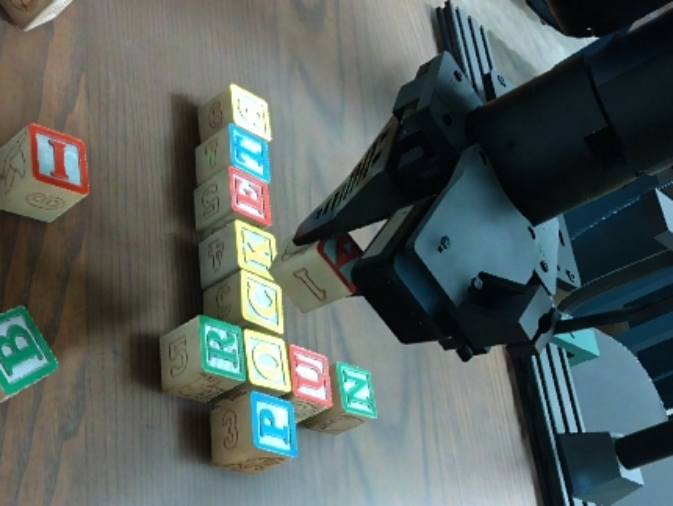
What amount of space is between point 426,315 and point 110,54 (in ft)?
0.967

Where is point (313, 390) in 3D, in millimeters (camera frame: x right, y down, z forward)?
(-12, 73, 534)

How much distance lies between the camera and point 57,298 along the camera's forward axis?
470mm

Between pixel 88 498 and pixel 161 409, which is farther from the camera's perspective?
pixel 161 409

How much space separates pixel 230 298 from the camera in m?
0.527

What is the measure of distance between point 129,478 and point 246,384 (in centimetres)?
7.6

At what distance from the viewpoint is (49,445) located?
0.432 m

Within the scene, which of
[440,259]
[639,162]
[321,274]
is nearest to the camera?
[440,259]

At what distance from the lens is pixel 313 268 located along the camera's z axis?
464 mm

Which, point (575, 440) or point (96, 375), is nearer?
point (96, 375)

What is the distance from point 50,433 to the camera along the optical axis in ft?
1.428

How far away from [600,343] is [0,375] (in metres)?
1.325

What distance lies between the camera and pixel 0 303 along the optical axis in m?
0.445

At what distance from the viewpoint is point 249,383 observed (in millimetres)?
499

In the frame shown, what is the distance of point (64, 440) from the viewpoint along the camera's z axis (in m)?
0.439

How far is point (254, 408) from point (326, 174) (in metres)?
0.241

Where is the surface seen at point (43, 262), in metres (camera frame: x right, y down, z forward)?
(-0.137, 0.004, 0.473)
